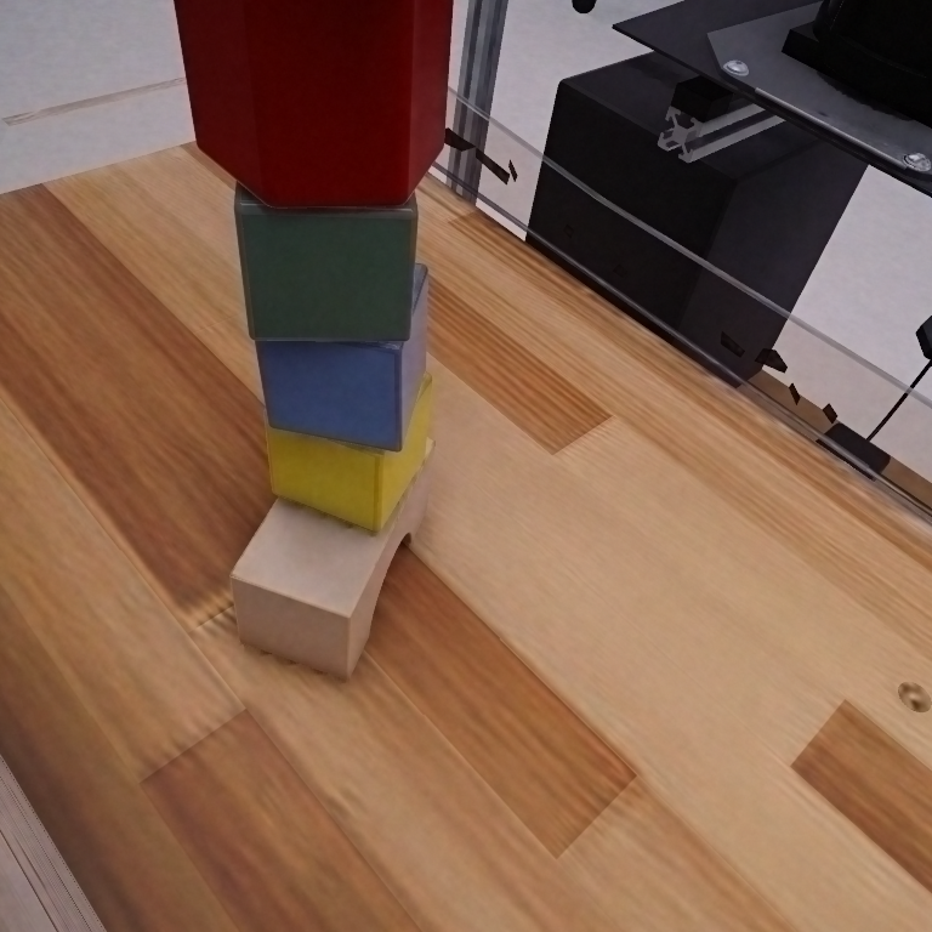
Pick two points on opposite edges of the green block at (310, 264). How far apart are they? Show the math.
Actual span ≈ 2.9 cm
Endpoints: (240, 260), (414, 270)
Span in pixels = √((414 − 240)² + (270 − 260)²) = 174 px
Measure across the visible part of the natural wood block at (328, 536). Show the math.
Actual span ≈ 3.2 cm
Endpoints: (269, 509), (389, 564)
Span in pixels = √((389 − 269)² + (564 − 509)²) = 132 px
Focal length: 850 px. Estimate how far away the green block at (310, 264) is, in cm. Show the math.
Depth = focal length × actual span / span in pixels = 850 × 2.9 / 174 = 14.2 cm
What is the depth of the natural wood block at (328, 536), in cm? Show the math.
Depth = focal length × actual span / span in pixels = 850 × 3.2 / 132 = 20.6 cm
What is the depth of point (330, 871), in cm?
17.9
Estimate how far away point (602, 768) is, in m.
0.202
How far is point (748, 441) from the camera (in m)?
0.286
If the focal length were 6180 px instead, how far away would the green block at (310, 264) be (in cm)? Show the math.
Depth = focal length × actual span / span in pixels = 6180 × 2.9 / 174 = 103.0 cm
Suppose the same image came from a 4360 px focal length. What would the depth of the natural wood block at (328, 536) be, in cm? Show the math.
Depth = focal length × actual span / span in pixels = 4360 × 3.2 / 132 = 105.7 cm
